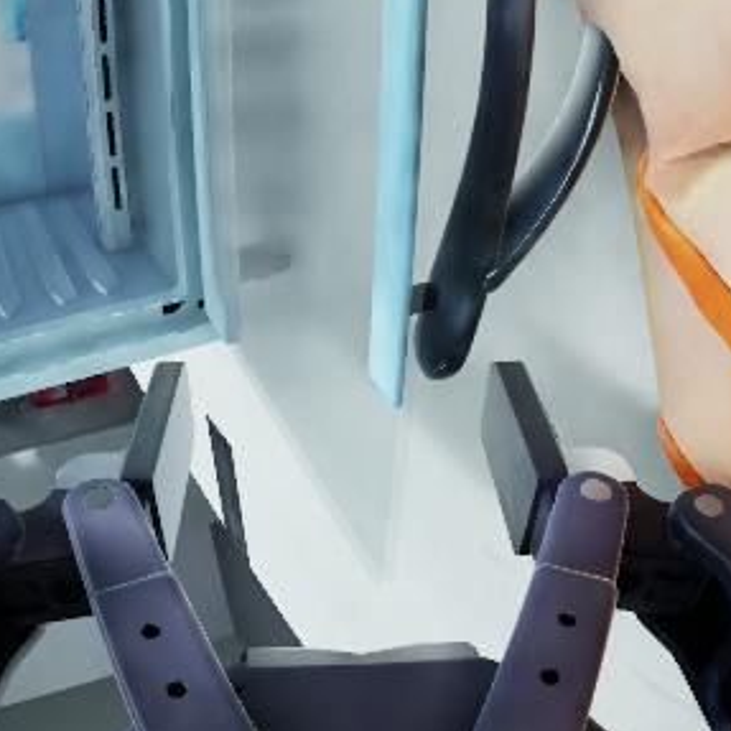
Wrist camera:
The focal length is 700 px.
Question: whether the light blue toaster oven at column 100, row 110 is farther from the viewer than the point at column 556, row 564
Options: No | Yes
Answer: Yes

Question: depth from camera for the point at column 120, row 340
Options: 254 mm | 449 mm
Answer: 254 mm

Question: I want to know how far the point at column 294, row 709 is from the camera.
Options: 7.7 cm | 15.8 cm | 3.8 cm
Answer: 7.7 cm

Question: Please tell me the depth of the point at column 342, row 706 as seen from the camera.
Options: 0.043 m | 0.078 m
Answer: 0.078 m

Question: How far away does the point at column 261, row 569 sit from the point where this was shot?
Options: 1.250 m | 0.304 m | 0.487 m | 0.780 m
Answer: 0.487 m

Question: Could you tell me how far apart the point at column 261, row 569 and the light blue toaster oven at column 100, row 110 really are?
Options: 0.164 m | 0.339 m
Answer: 0.339 m

